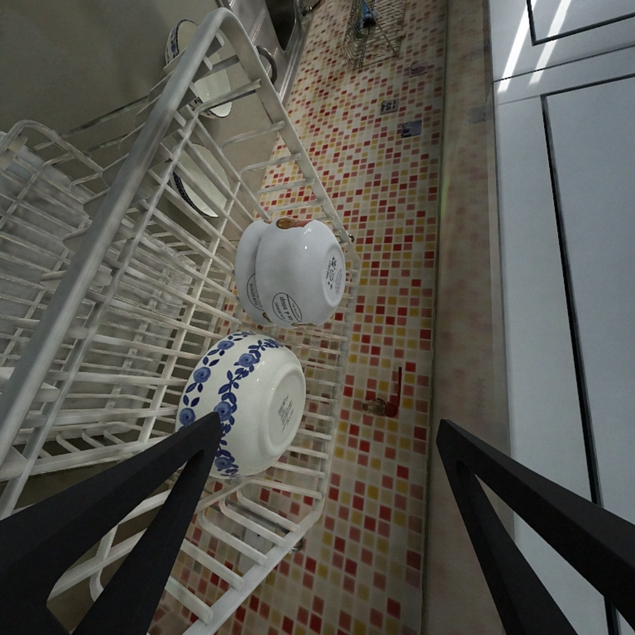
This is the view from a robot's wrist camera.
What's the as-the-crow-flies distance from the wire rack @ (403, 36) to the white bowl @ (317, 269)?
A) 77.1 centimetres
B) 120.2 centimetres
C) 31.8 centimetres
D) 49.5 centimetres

B) 120.2 centimetres

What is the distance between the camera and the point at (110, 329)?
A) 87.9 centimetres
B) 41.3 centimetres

B) 41.3 centimetres

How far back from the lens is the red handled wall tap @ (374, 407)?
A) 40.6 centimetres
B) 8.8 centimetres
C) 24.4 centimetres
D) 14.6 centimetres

A) 40.6 centimetres

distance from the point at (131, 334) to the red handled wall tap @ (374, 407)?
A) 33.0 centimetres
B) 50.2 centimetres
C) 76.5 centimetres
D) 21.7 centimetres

B) 50.2 centimetres

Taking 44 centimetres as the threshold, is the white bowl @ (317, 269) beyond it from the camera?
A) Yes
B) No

B) No

